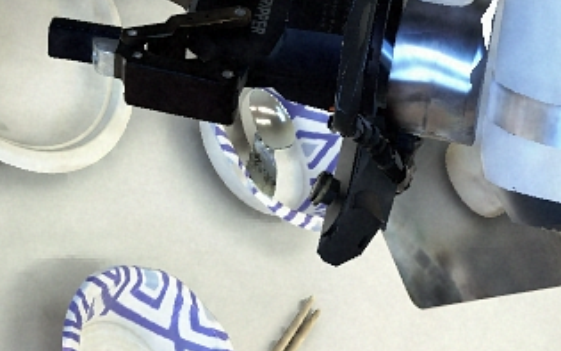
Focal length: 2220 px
- If you measured straight from point (x=455, y=72) to the metal scoop @ (x=275, y=127) with a ruler, what would you get?
- Around 1.5 feet, point to point.
- Distance to point (x=84, y=170) exceeds distance to point (x=205, y=111) by how much?
- 1.0 feet, approximately.
- Is point (x=455, y=72) nearer to the camera than the metal scoop @ (x=275, y=127), or the other way round?
- Point (x=455, y=72) is closest.
